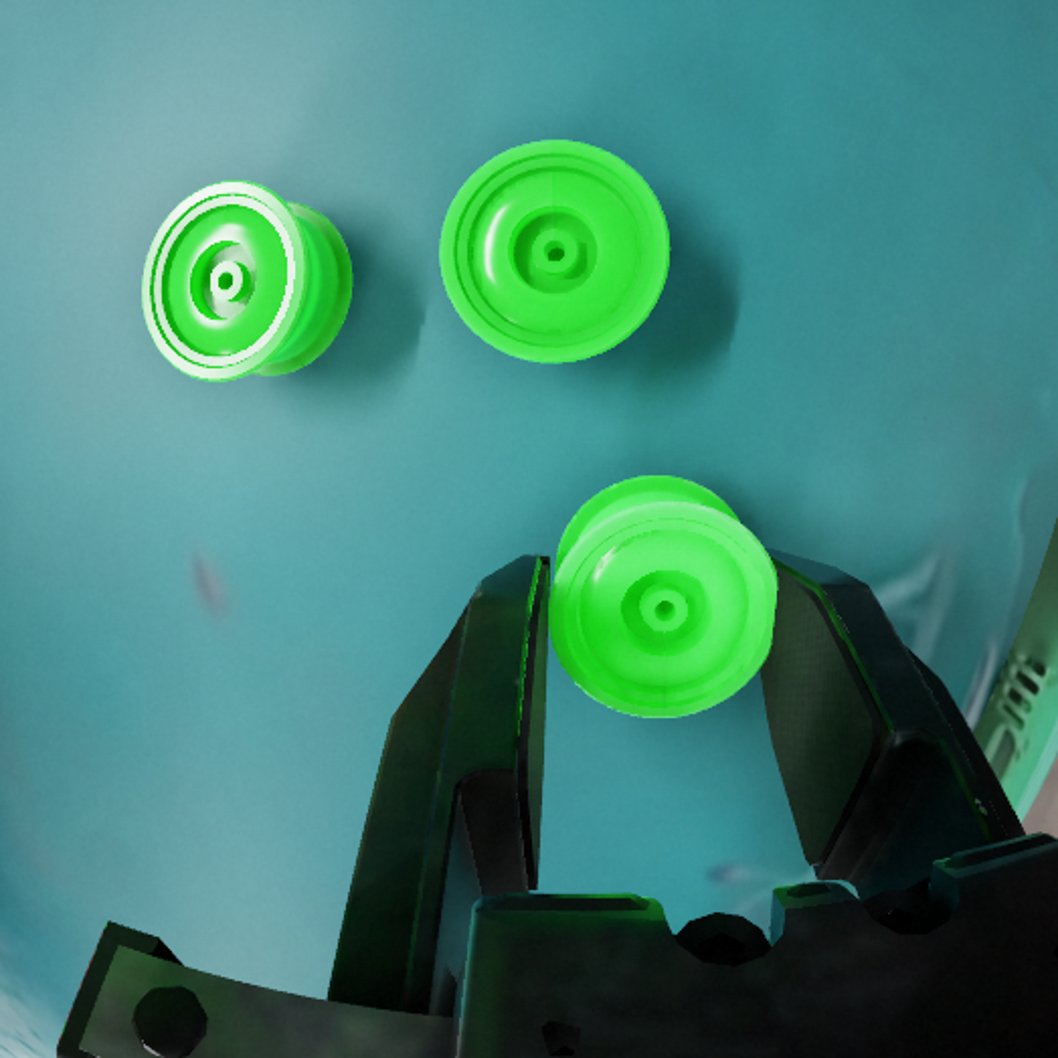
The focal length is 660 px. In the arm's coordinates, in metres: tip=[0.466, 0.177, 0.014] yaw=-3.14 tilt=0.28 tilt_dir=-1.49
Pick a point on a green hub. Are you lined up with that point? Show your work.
Green hub: pixel (510, 247)
Where the gripper would land: (649, 542)
Offset right in the image: about -0.022 m
Offset up in the image: about 0.051 m
Image right, in the arm's axes = (cos(yaw), sin(yaw)) = (cos(-3.14), sin(-3.14)) = (-1.000, -0.002)
Image up, in the arm's axes = (-sin(yaw), cos(yaw)) = (0.002, -1.000)
Move = offset right * image right + offset up * image up = -0.022 * (-1.000, -0.002) + 0.051 * (0.002, -1.000) = (0.022, -0.051) m
Goal = tip + move = (0.466, 0.177) + (0.022, -0.051) = (0.488, 0.126) m
Length of the move = sqrt(0.022^2 + (-0.051)^2) = 0.056 m
Lined up (within 0.02 m)? 0.056 >= 0.02, so no
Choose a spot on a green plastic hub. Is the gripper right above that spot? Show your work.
Green plastic hub: pixel (215, 302)
Where the gripper would land: (649, 542)
Offset right in the image: about -0.075 m
Offset up in the image: about 0.047 m
Image right, in the arm's axes = (cos(yaw), sin(yaw)) = (cos(-3.14), sin(-3.14)) = (-1.000, -0.002)
Image up, in the arm's axes = (-sin(yaw), cos(yaw)) = (0.002, -1.000)
Move = offset right * image right + offset up * image up = -0.075 * (-1.000, -0.002) + 0.047 * (0.002, -1.000) = (0.075, -0.047) m
Goal = tip + move = (0.466, 0.177) + (0.075, -0.047) = (0.541, 0.130) m
Length of the move = sqrt(0.075^2 + (-0.047)^2) = 0.089 m
Lined up (within 0.02 m)? 0.089 >= 0.02, so no
